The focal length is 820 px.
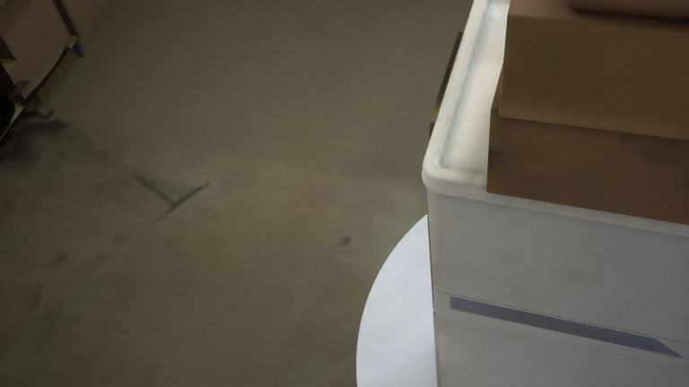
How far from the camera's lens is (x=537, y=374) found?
3.459 feet

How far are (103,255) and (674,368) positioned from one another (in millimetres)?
2099

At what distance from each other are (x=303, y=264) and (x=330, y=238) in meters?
0.123

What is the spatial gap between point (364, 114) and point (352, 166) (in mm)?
234

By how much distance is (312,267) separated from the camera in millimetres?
2558

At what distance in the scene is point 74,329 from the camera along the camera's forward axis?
2.534 metres

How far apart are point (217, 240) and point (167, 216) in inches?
8.41

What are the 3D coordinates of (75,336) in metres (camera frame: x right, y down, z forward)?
(-0.825, 0.440, 2.519)

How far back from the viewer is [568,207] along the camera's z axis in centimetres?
75.4

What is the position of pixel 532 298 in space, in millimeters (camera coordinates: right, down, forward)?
(208, 117, 909)

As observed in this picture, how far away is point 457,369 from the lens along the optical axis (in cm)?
111.7

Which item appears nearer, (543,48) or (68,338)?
(543,48)

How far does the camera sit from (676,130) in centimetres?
63.1

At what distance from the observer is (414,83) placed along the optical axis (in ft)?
9.710

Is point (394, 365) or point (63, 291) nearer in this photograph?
point (394, 365)

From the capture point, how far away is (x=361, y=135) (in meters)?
2.848

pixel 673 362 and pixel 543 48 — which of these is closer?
pixel 543 48

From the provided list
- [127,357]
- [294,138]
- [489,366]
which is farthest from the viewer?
[294,138]

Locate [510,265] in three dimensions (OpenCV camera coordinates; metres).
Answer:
(0.175, 0.076, 0.868)

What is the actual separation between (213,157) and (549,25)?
7.762 ft

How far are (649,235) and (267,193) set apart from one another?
2.068 m

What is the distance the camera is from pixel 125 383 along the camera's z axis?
2.404 meters

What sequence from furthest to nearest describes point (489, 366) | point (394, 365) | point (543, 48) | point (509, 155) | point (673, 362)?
1. point (394, 365)
2. point (489, 366)
3. point (673, 362)
4. point (509, 155)
5. point (543, 48)
